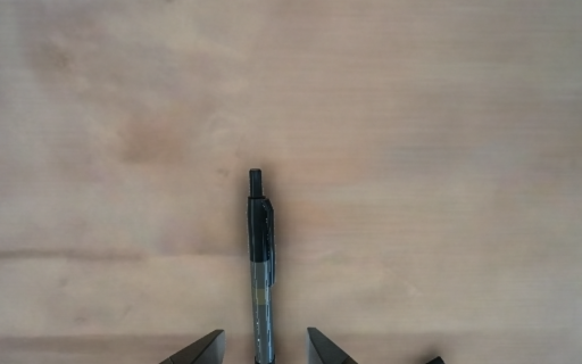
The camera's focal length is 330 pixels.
Query: Given 69 mm, is the black pen at (258,258) nearer the camera than that? (Y/N)
Result: N
Query: I'm trying to tell which is farther from the camera, the spot at (208,141) or the spot at (229,356).
Result: The spot at (229,356)
Query: How far does the spot at (208,167) lie from the point of view of this shot (millimeters)?
Result: 153 mm
Query: Say the depth of the spot at (106,211). Measure in millimeters.
Result: 157 mm
Query: Could you estimate how far the spot at (575,236) is from the camera (millimeters)?
Result: 165 mm
Query: Need depth of the spot at (442,91) from the camera. Measure in millimeters.
Result: 148 mm
Query: Could you work out the distance between the spot at (208,167) and the black pen at (258,258) (millimeters)?
Result: 48 mm
Query: What's the camera's distance to the spot at (541,218) (millimeters)?
Result: 163 mm
